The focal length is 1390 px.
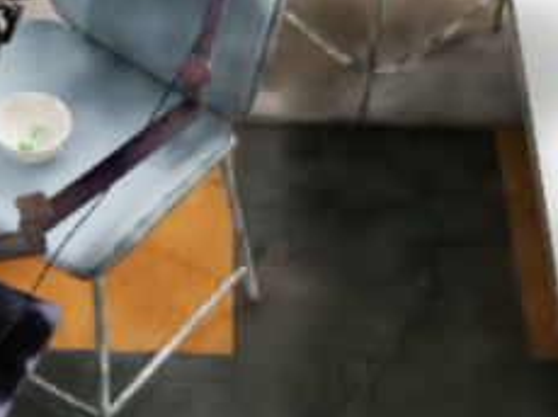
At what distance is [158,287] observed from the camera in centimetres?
289.9

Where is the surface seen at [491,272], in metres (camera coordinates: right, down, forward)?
(0.453, 0.138, 2.987)

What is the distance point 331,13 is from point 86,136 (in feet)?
3.963

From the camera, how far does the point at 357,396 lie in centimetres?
278.2

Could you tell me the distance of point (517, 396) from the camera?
281.1 centimetres

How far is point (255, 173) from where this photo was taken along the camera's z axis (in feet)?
10.170

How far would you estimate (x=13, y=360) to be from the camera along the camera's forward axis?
184.3 centimetres

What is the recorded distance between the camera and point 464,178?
3.135 metres

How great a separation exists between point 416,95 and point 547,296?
600 millimetres

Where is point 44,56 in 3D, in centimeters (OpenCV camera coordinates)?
(-41.5, -26.9, 244.6)

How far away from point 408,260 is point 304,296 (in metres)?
0.248

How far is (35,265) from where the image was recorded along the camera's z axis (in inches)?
114.50

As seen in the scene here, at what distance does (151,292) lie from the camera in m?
2.891
